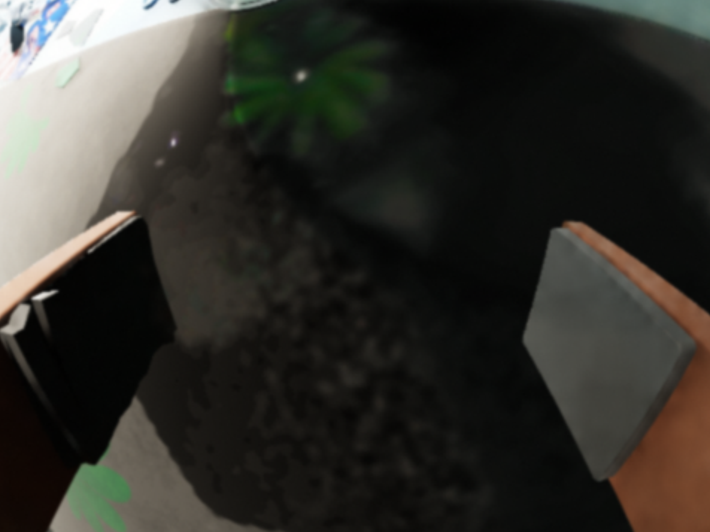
> How far are the spot at pixel (302, 420) and the spot at pixel (333, 379) from each other? Use cm.
4.3
> How far are the spot at pixel (169, 210) and the spot at pixel (293, 300) from each other? Use cm.
14.9
> How far are the spot at pixel (498, 35) and the spot at pixel (284, 158) from each other? Use cm.
21.1
